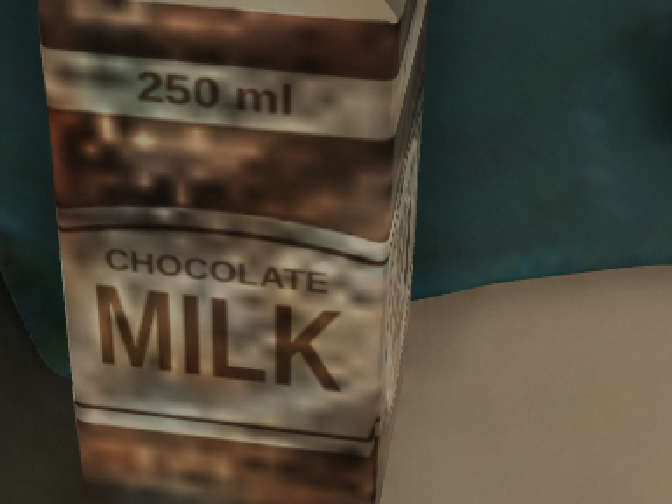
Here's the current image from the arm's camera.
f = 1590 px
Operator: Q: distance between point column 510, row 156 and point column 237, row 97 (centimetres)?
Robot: 5.4 cm
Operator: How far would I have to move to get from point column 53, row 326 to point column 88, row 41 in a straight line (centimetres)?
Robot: 8.2 cm
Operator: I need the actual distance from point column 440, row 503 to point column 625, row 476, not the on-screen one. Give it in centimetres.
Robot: 3.0 cm
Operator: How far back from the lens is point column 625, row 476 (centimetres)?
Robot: 24.6 cm
